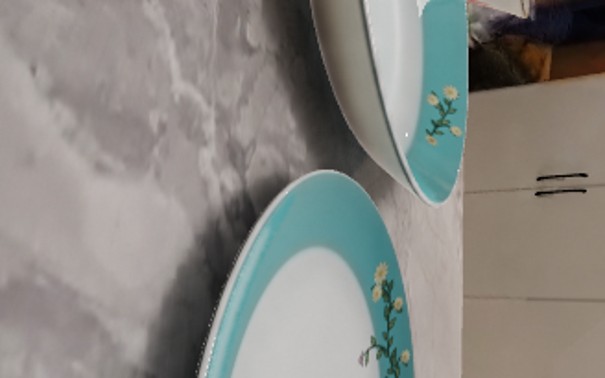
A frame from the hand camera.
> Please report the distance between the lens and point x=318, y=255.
The depth of point x=318, y=255 is 204 mm.
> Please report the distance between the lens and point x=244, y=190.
The depth of point x=244, y=190 is 175 mm.
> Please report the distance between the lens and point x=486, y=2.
The depth of point x=486, y=2 is 399 mm.
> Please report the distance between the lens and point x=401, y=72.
The depth of point x=401, y=72 is 334 mm.
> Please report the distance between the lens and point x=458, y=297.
The depth of point x=458, y=297 is 487 mm.
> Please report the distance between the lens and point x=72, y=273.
The depth of point x=72, y=273 is 110 mm.
